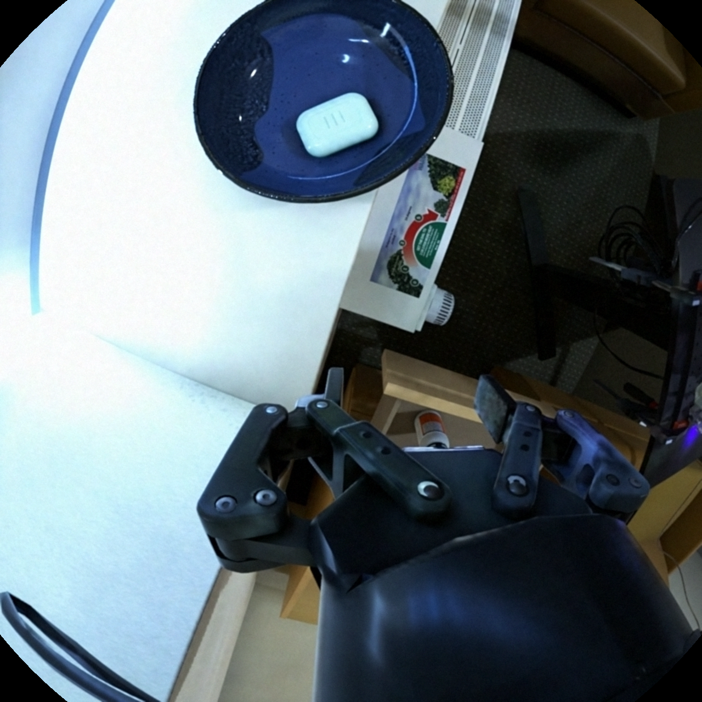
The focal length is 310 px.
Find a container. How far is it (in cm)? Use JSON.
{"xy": [432, 431], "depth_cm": 48.9}
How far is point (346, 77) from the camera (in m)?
0.188
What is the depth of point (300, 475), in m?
1.371
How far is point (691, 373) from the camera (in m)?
0.288
